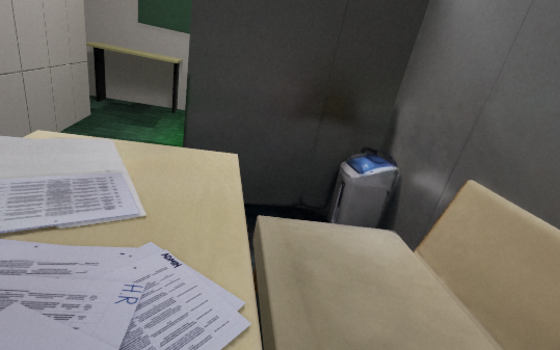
Along the camera's viewing axis, how much farther is the white folder at (40, 159) than the printed sheet at (69, 257)? Answer in a sentence. -> How much farther the white folder at (40, 159) is than the printed sheet at (69, 257) from the camera: 27.4 cm.
Does the camera see the grey bin at (368, 184) at a greater distance than the spot at (521, 332)? Reply YES or NO. -> YES.
Between the printed sheet at (69, 257) and the grey bin at (368, 184), what's the distance? Answer in a sentence. -> The actual distance between the printed sheet at (69, 257) and the grey bin at (368, 184) is close to 169.2 cm.
Is the spot at (467, 233) more than 67 cm from where the picture was taken? Reply YES or NO. -> YES.
Report the depth difference of the spot at (299, 341) with respect to the spot at (29, 346). Answer in a sentence. -> The spot at (299, 341) is more remote from the camera than the spot at (29, 346) by 45.0 cm.
Work out how far the spot at (109, 273) is from the camera's viewpoint. Answer in a sentence. -> Relative to the camera, the spot at (109, 273) sits at a depth of 44.3 cm.
